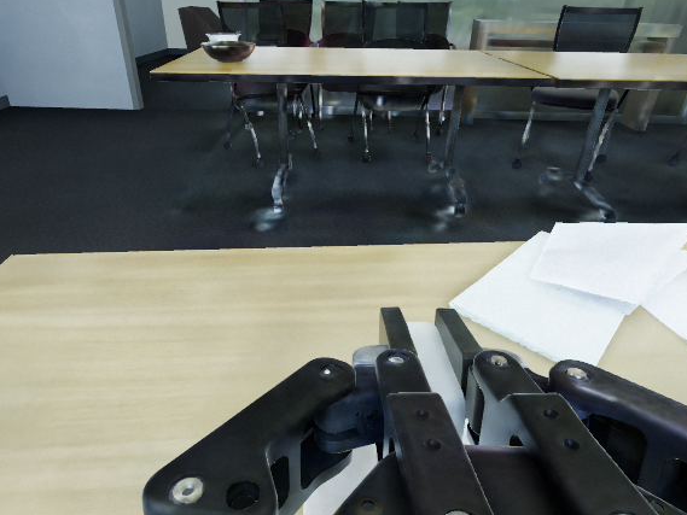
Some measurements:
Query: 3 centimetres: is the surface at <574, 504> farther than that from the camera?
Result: Yes
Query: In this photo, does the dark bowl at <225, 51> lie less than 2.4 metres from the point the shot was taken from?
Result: Yes
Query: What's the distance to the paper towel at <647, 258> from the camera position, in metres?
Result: 0.406
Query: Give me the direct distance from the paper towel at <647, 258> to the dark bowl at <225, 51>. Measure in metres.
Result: 1.548
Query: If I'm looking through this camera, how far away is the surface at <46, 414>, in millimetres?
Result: 287
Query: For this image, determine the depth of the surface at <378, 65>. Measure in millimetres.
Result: 1650
